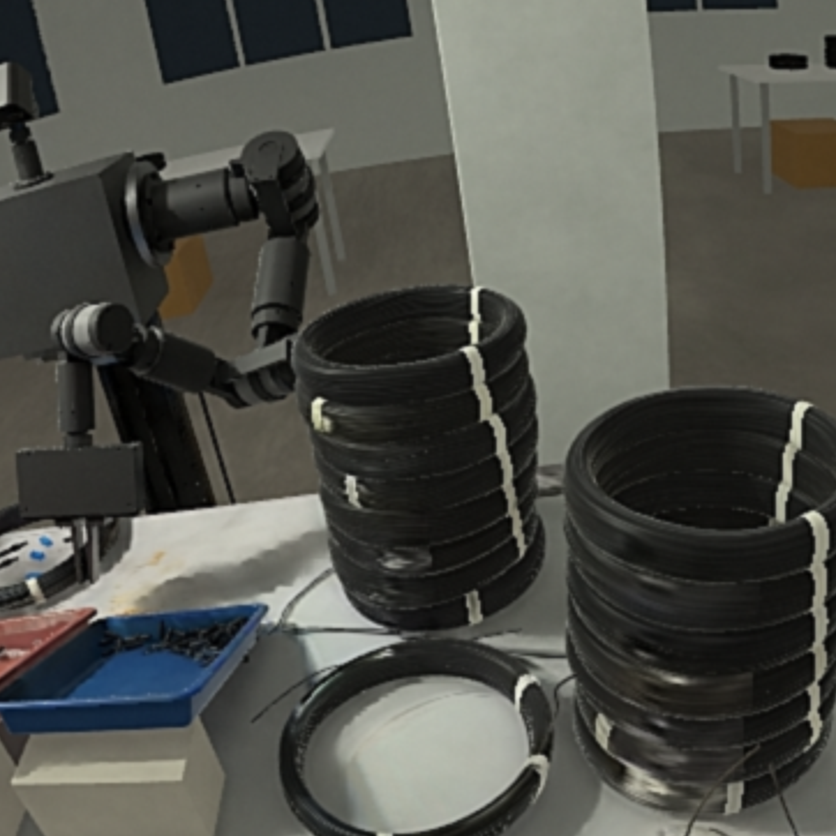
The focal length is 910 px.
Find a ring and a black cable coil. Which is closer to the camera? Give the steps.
Ring: at (467, 518), depth ~ 93.6 cm
Black cable coil: at (305, 809), depth ~ 79.6 cm
Depths: 79.6 < 93.6
Answer: black cable coil
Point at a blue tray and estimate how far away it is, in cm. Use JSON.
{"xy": [35, 707], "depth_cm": 78.6}
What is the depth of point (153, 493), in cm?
178.9
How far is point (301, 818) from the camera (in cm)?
80.6
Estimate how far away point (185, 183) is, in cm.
123.1
